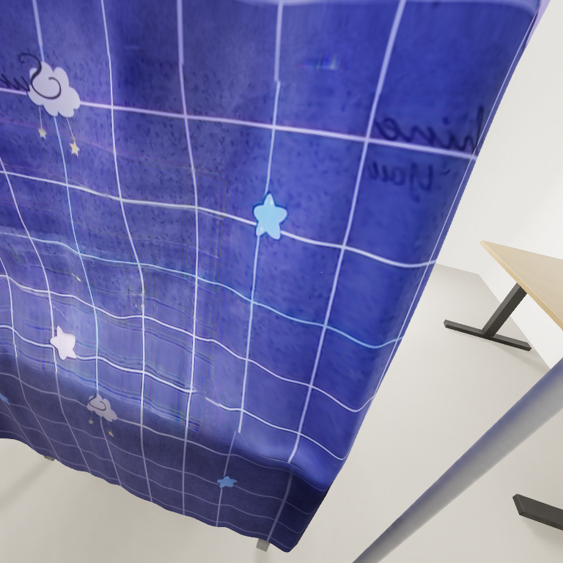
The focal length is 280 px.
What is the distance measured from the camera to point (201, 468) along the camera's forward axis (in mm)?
595

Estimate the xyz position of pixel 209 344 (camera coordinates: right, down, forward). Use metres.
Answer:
(-0.124, 0.108, 0.474)

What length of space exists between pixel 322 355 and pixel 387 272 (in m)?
0.156

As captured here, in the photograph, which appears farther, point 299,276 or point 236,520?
point 236,520

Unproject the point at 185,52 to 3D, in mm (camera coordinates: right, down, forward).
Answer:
(-98, -236, 283)

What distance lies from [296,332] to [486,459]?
23.5 cm

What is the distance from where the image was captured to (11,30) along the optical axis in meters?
0.337

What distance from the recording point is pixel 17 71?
1.170 feet

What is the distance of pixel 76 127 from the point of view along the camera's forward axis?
1.223 feet

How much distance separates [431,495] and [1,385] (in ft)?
3.001

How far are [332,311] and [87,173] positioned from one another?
1.290ft

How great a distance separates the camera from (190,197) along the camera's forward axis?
38.0 cm

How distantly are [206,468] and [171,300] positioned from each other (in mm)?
387

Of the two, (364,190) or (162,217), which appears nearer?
(364,190)

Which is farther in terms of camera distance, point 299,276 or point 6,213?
point 6,213

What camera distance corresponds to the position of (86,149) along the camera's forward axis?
1.236 ft

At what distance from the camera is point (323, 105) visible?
27.6 cm

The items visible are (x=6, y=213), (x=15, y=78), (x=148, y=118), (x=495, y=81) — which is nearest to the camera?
(x=495, y=81)

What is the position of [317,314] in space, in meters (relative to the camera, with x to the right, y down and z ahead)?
(0.048, 0.045, 0.369)

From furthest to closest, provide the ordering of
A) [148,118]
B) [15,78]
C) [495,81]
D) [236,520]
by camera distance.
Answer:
[236,520] → [15,78] → [148,118] → [495,81]

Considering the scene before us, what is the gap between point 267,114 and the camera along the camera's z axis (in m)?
0.308

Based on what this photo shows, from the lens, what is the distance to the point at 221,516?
2.328 ft

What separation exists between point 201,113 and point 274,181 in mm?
113
